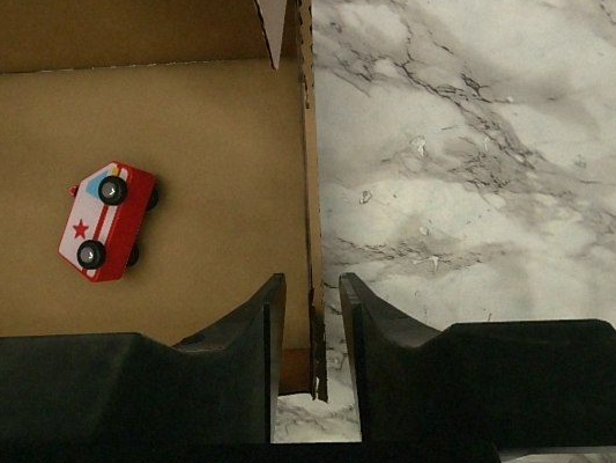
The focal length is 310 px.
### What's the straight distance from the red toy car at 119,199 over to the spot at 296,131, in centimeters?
10.6

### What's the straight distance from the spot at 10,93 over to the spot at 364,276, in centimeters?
25.0

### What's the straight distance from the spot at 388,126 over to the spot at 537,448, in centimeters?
18.7

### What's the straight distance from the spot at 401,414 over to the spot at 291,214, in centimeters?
14.4

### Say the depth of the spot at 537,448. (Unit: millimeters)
29

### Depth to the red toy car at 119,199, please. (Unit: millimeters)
170

